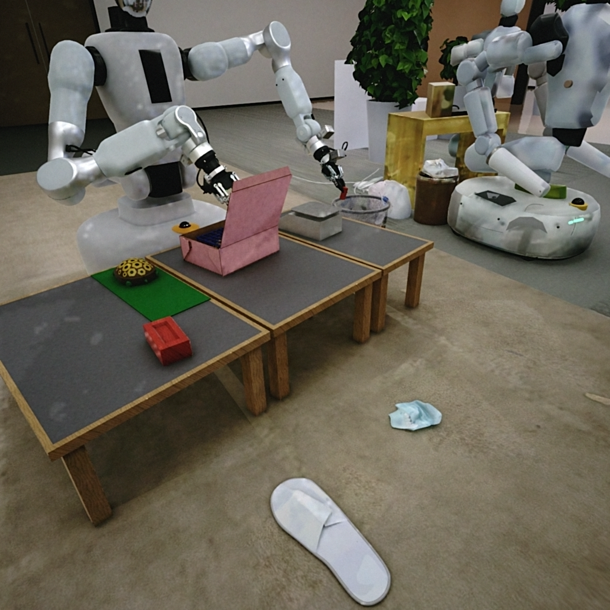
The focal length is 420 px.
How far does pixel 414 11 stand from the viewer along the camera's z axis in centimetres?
276.9

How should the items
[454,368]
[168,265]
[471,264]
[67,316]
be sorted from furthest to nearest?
[471,264], [168,265], [454,368], [67,316]

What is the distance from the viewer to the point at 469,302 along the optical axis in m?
1.516

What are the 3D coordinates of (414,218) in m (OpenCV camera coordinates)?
(0.590, -0.464, 2.273)

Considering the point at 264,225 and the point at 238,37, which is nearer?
the point at 264,225

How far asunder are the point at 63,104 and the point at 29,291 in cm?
85.0

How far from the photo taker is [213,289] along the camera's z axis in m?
1.135

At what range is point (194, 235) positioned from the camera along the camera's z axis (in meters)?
1.302

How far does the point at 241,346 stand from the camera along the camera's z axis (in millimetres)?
907

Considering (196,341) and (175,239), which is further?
(175,239)

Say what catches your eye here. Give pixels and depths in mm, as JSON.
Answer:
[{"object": "white slipper", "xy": [301, 513], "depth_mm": 815}, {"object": "red rectangular block", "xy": [175, 340], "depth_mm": 861}, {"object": "wide table", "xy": [76, 367], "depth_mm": 859}, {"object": "light grey box", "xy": [310, 217], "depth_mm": 1429}]

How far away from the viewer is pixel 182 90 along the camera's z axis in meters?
1.368

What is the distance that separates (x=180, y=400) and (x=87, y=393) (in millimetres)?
345

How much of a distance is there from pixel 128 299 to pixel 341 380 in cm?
60.9

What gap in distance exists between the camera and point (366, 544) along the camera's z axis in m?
0.768

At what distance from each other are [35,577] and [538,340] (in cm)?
137.2

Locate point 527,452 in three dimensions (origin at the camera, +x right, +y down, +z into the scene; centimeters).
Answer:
(49.7, 33.0, 94.0)

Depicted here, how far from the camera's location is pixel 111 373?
83.9 cm
